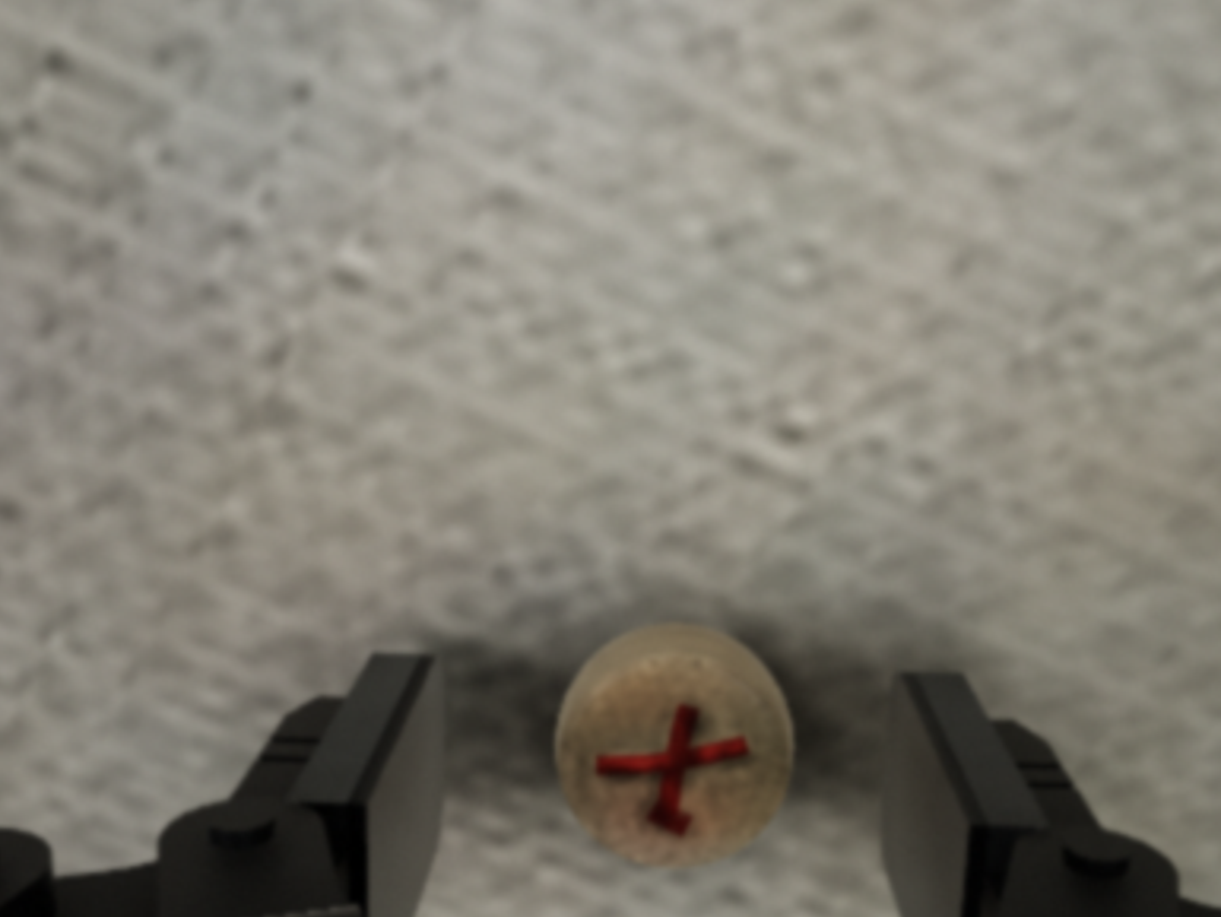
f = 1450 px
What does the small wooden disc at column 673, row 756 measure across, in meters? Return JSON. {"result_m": 0.024}
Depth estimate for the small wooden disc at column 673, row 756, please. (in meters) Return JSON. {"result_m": 0.151}
